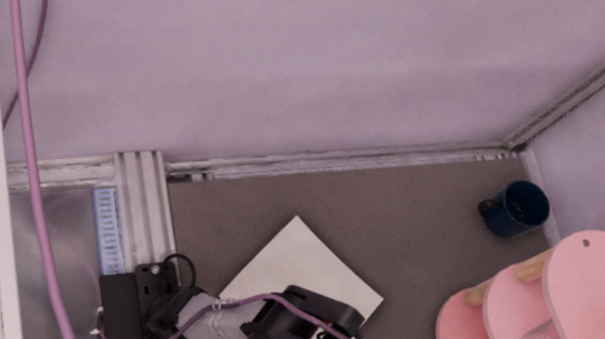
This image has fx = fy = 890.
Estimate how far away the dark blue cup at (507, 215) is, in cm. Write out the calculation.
Physical span: about 11.8 cm
Endpoints: (487, 228), (544, 192)
Span in the image = sqrt((544 - 487)^2 + (228 - 192)^2) = 67 px
Distance = focal length * physical span / span in the image = 890 * 11.8 / 67 = 156.7 cm
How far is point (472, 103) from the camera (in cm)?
159.6
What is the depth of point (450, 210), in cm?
165.6
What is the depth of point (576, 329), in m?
1.21
